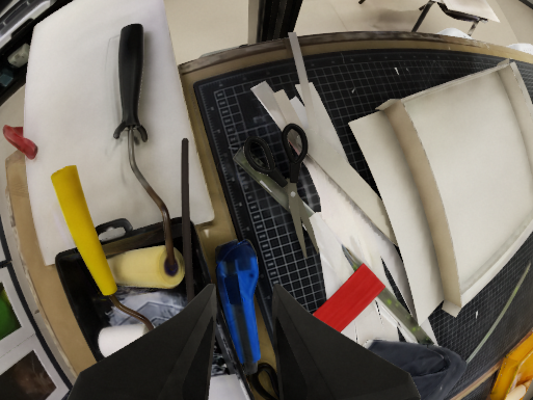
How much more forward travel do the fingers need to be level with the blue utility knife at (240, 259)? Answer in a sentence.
The gripper's remaining advance to be level with the blue utility knife at (240, 259) is 11.3 cm.

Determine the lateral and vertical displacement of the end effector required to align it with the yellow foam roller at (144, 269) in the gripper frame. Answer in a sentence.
In the gripper's frame, pointing the fingers straight at the yellow foam roller at (144, 269) calls for a shift of 7.8 cm left and 3.3 cm down.

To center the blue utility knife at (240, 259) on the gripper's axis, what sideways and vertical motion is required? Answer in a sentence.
To line the gripper up with the blue utility knife at (240, 259) in its own frame, it should move 0.5 cm left and 5.5 cm down.

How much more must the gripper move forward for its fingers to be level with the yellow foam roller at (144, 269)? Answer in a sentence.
Along the gripper's pointing direction, the yellow foam roller at (144, 269) lies ahead of the fingertips by 6.3 cm.

